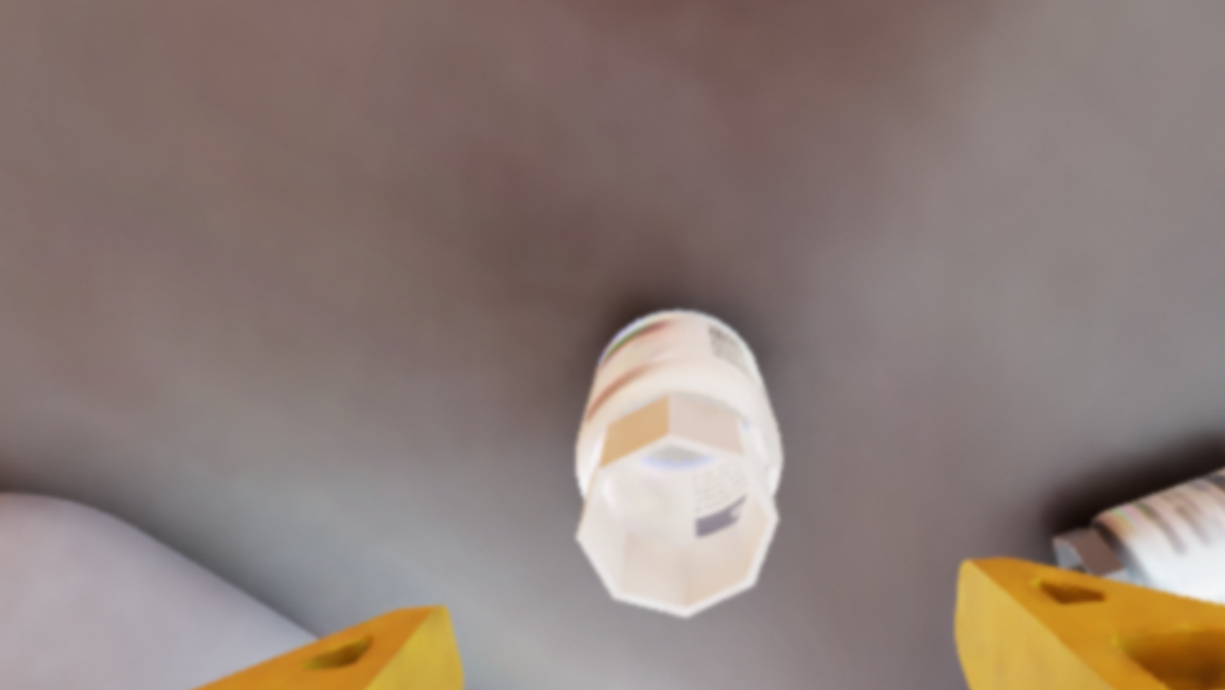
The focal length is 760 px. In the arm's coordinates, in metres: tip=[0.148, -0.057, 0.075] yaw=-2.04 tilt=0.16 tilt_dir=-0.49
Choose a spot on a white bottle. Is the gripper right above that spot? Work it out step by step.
White bottle: pixel (675, 511)
Going straight down, the gripper lands at: (691, 388)
Gap right in the picture ≈ -0.005 m
Gap up in the picture ≈ -0.017 m
Picture right, in the arm's axes = (cos(yaw), sin(yaw)) = (cos(-2.04), sin(-2.04)) = (-0.452, -0.892)
Picture up, in the arm's axes = (-sin(yaw), cos(yaw)) = (0.892, -0.452)
Move = gap right × picture right + gap up × picture up = -0.005 × (-0.452, -0.892) + (-0.017) × (0.892, -0.452) = (-0.013, 0.012) m
Goal = tip + move = (0.148, -0.057) + (-0.013, 0.012) = (0.135, -0.045) m
Distance to move = √((-0.013)² + 0.012²) = 0.018 m
Lined up (within 0.02 m)? 0.018 < 0.02, so yes
